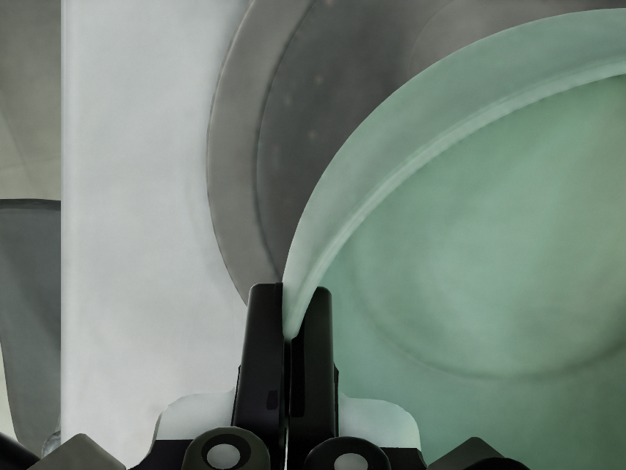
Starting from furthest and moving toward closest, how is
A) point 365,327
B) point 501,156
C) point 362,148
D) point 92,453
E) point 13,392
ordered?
point 13,392 > point 365,327 > point 501,156 > point 362,148 > point 92,453

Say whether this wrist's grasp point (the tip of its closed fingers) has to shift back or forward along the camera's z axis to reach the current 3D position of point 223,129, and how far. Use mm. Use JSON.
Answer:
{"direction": "forward", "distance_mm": 26}

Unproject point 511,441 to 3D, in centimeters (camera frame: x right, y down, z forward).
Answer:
(4.7, 4.9, 20.7)

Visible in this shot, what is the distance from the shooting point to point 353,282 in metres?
0.191

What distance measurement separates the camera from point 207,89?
0.613 feet

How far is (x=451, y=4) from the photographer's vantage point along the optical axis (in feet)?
0.813

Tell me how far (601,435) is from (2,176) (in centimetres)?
110.2

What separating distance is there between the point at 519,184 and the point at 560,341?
4.7 centimetres

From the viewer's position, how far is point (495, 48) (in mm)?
137

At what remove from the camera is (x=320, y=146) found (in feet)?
0.801

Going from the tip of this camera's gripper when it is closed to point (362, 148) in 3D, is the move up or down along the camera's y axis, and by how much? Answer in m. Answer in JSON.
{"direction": "up", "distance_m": 0.032}

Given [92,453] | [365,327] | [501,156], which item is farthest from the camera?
[365,327]

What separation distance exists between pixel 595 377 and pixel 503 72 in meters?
0.109

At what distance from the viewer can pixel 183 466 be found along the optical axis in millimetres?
117

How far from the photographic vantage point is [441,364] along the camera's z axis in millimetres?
207

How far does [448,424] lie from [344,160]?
88mm

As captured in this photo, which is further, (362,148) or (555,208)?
(555,208)

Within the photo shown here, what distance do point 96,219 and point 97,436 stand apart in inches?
2.77

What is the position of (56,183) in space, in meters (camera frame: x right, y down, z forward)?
(-0.355, -0.071, 1.193)

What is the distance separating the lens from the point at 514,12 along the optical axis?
9.87 inches

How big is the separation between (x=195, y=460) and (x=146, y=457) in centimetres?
1.1

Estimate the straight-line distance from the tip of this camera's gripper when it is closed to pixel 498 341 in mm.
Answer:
64

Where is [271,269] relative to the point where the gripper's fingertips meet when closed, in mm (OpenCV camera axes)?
(-6, -9, 47)

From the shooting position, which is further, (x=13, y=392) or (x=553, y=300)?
(x=13, y=392)

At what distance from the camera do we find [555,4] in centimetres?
25.0

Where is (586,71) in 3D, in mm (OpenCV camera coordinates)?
(38, -22, 120)
